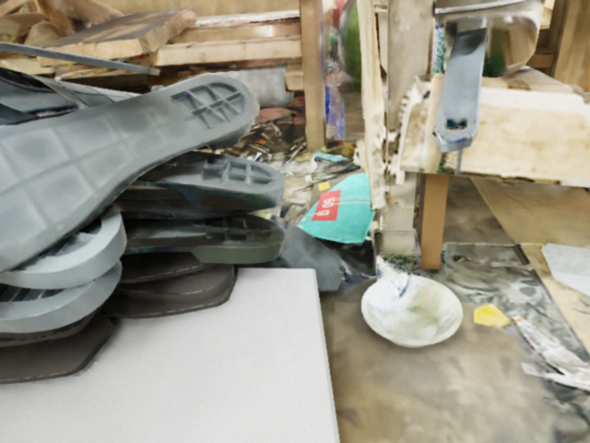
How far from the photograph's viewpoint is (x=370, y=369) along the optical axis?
355 millimetres

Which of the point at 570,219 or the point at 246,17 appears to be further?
the point at 246,17

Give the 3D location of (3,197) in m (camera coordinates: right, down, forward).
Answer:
(-0.161, -0.013, 0.245)

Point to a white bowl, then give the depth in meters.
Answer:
[420,316], 0.393 meters

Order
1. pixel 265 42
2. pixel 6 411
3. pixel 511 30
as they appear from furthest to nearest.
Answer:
1. pixel 265 42
2. pixel 511 30
3. pixel 6 411

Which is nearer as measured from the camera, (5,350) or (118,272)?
(118,272)

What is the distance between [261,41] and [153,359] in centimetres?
55.4

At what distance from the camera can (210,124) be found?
1.159 ft

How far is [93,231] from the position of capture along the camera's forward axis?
0.258 metres

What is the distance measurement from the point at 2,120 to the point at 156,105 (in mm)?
101

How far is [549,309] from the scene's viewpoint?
15.52 inches

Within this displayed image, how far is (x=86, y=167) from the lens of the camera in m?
0.276

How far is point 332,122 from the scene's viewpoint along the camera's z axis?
86.3cm

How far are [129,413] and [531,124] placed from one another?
35.4cm

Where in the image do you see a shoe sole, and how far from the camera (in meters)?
[18,211], 0.242 meters

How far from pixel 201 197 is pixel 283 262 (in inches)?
4.94

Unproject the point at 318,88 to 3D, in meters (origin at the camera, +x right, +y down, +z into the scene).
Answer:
(0.037, -0.208, 0.690)

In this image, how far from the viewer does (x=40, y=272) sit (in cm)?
22.9

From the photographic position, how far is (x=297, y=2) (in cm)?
124.3
